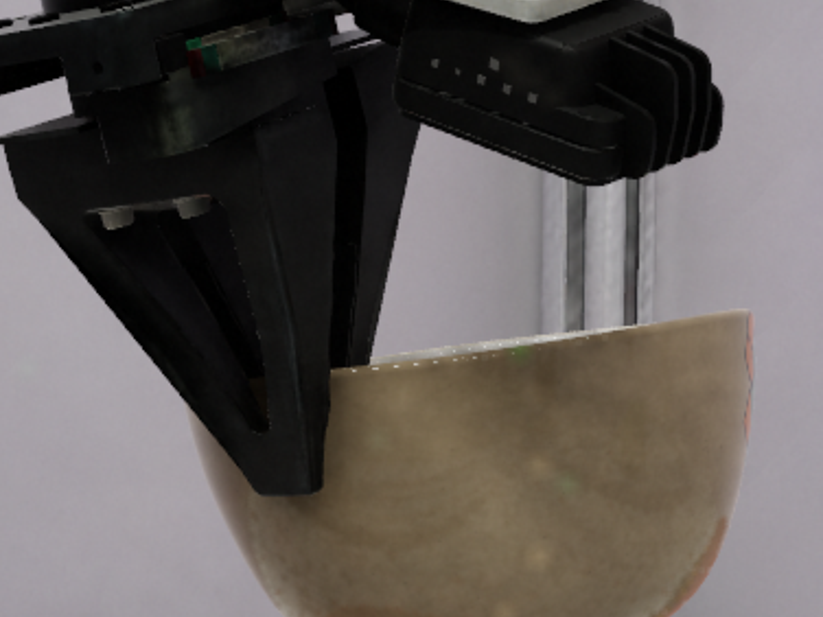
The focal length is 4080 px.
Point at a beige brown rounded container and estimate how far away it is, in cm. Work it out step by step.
Pixel: (484, 578)
Edge pixels: (236, 545), (741, 479)
Apparent size = sqrt((741 - 236)^2 + (545 - 479)^2) = 509 px
Physical size ≈ 10.0 cm
Depth = focal length * physical size / apparent size = 4080 * 10.0 / 509 = 80.2 cm
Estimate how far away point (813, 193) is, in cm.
140.4
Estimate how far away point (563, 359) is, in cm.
77.1
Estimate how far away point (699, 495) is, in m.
0.79
